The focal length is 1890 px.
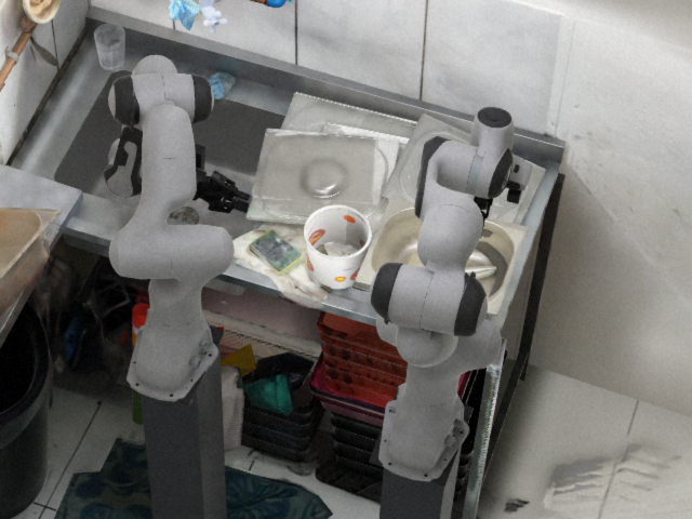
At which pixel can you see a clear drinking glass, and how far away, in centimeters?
(116,37), 465.3 centimeters

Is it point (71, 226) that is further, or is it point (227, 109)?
point (227, 109)

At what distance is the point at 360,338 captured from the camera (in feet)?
14.404

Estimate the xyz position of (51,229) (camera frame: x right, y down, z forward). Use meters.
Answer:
(-0.653, -0.066, 4.186)

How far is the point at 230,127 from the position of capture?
184.57 inches

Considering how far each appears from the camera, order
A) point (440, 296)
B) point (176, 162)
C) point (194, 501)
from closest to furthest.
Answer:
point (440, 296), point (176, 162), point (194, 501)

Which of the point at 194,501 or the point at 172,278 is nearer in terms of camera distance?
the point at 172,278

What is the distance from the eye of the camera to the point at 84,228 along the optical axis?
434.8 centimetres

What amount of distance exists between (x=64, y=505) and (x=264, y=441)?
0.547 metres

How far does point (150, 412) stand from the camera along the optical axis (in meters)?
4.318

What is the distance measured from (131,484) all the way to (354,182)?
1117 mm

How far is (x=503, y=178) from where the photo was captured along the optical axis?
374.5cm

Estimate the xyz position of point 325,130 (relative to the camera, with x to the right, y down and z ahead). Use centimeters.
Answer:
(-4.8, -30.8, 450.9)

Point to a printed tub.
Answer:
(344,234)

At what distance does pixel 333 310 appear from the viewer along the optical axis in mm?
4250

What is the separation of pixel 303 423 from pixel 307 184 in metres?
0.737

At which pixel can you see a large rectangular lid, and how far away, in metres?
(316, 116), 4.546 metres

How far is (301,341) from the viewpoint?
5.111 meters

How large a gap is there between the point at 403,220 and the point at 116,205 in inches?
26.64

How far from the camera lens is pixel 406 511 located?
4.277 m
